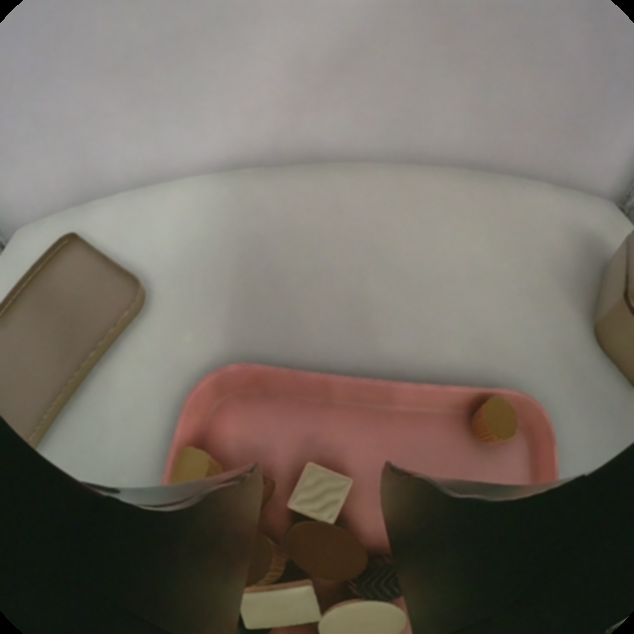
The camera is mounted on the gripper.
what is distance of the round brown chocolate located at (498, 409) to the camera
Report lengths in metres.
0.140 m
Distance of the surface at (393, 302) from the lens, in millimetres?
207 mm
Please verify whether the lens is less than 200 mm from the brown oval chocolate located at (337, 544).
Yep
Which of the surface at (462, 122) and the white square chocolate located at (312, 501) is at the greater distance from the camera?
The surface at (462, 122)
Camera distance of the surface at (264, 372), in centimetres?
16.0 cm
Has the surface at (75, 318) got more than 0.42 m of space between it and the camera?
Nope
